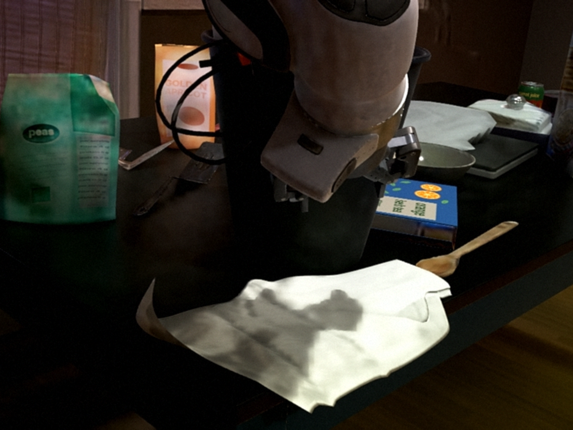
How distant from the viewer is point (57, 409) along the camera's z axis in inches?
74.34

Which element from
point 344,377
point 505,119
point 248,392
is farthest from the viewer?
point 505,119

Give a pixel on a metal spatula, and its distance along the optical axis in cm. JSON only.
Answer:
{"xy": [206, 174], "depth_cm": 125.4}

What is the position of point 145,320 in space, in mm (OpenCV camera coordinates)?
(-137, 103, 733)

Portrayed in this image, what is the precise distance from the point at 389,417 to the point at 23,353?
3.375 ft

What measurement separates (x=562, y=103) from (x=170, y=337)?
44.53 inches

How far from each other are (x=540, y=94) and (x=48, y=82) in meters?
1.31

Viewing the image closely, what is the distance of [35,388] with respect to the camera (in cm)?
196.9

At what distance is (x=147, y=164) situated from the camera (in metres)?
1.32

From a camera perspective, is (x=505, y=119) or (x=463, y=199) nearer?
(x=463, y=199)

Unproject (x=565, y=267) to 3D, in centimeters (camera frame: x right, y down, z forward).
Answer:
(44.5, 8.4, 118.9)

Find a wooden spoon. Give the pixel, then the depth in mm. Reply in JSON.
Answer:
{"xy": [434, 265], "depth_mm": 971}

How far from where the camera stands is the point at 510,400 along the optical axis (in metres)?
2.07

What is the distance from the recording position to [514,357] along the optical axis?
2303 millimetres

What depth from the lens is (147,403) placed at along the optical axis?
79.7 cm

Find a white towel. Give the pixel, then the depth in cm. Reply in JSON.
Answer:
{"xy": [305, 334], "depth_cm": 77.0}

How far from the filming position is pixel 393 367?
0.76 m

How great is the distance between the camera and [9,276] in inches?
38.55

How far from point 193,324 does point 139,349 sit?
6.0 cm

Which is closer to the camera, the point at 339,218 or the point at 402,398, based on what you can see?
the point at 339,218
